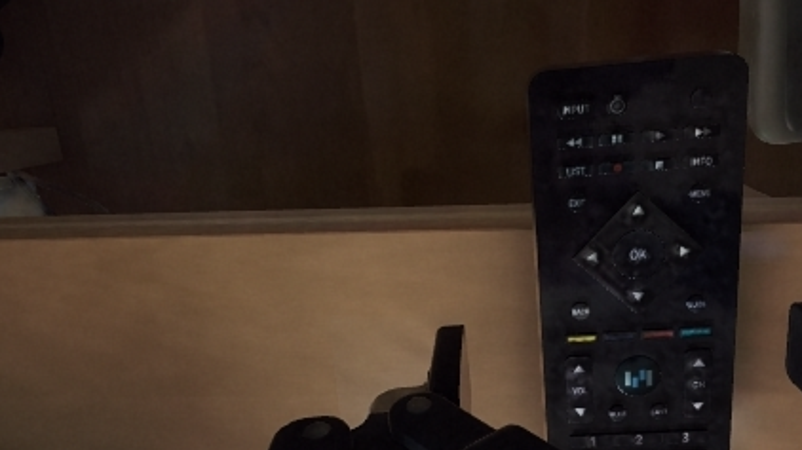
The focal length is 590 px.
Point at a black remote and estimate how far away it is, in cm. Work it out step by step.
Pixel: (631, 312)
Endpoints: (535, 270), (738, 259)
Apparent size = sqrt((738 - 535)^2 + (270 - 259)^2) = 203 px
Real size: about 5.5 cm
Depth = focal length * real size / apparent size = 590 * 5.5 / 203 = 16.0 cm
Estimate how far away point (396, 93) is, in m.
0.90
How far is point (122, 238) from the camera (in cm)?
19.8
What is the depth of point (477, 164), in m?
0.92
